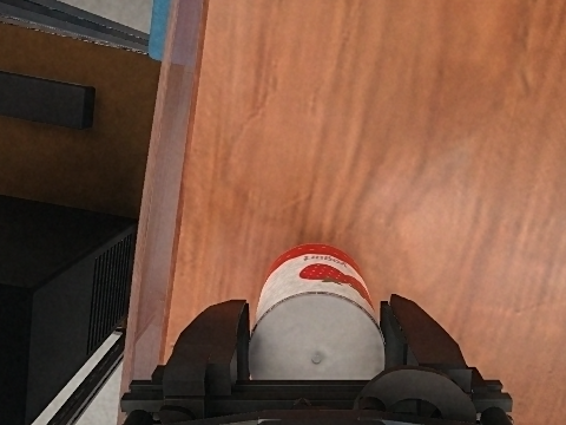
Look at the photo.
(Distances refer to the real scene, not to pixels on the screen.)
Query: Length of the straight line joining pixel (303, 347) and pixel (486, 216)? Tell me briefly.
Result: My estimate is 4.7 in.
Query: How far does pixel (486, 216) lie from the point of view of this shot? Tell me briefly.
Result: It's about 9.3 in away.
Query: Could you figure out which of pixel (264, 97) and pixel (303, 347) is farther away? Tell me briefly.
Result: Pixel (264, 97) lies farther out.
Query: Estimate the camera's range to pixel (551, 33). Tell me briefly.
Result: Depth: 8.6 in.
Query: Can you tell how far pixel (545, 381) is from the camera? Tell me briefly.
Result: Estimated at 9.9 in.
